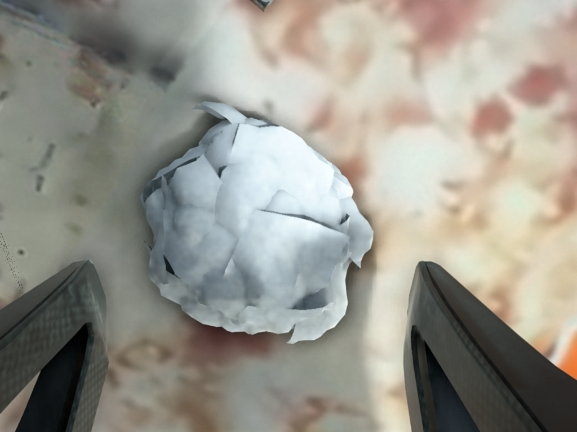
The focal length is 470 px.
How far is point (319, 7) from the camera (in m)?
0.11
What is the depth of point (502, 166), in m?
0.12
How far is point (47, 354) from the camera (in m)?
0.07
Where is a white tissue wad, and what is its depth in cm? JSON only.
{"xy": [274, 253], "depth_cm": 9.6}
